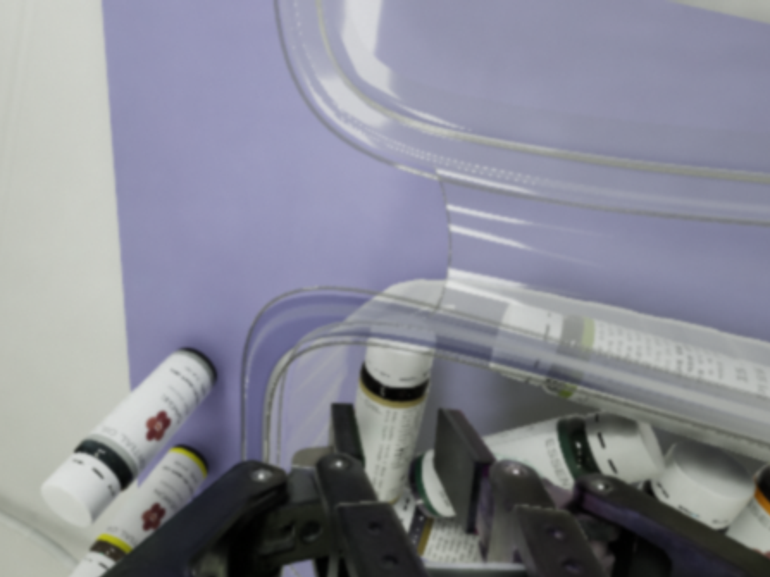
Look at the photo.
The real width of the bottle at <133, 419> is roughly 2.2 centimeters.
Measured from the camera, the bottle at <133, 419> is 18.6 centimeters away.
